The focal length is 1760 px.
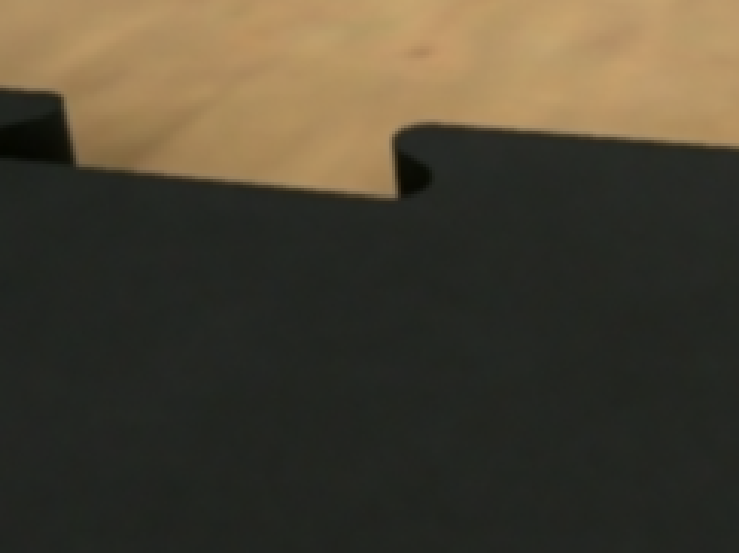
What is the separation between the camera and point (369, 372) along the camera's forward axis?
0.19m

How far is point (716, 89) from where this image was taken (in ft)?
0.91

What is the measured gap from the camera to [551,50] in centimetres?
29.6

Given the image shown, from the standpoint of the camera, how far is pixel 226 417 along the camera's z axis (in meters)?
0.19

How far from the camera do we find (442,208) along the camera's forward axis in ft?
0.71

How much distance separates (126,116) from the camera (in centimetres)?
28.8

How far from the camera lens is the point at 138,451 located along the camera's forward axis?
182mm
